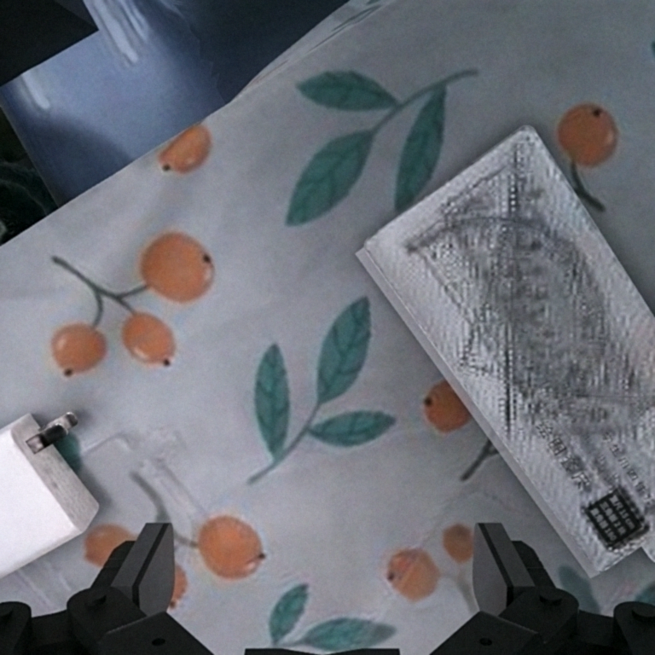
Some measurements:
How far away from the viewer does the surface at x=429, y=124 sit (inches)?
Approximately 10.7 in.
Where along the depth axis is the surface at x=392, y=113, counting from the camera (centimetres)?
Approximately 26.9 cm.
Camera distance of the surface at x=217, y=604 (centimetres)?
Approximately 31.4 cm.
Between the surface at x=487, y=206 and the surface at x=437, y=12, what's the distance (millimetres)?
Approximately 72 mm.
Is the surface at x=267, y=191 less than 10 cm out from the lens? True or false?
False.
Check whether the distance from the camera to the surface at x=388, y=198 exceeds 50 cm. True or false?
False.
